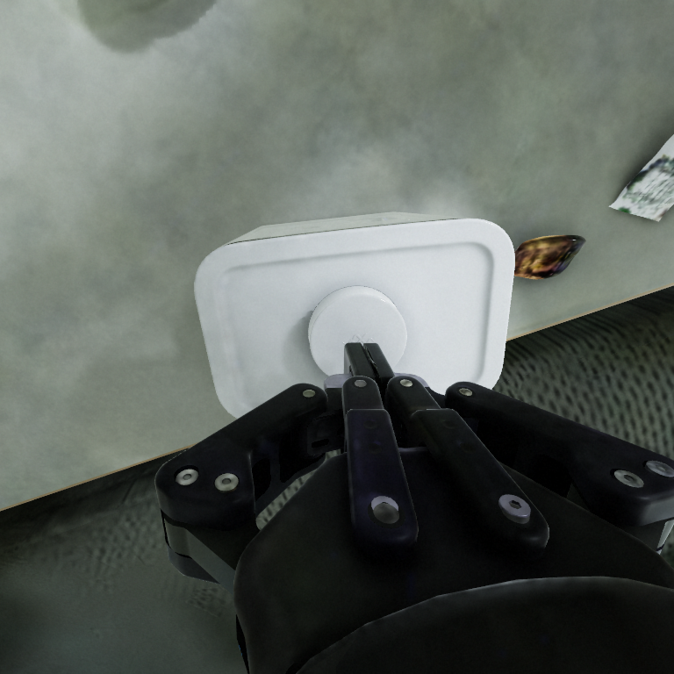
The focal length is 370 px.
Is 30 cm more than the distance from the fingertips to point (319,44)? yes
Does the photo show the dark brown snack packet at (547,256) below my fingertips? no
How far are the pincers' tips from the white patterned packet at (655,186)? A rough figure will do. about 33 cm
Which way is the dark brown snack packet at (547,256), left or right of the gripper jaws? right
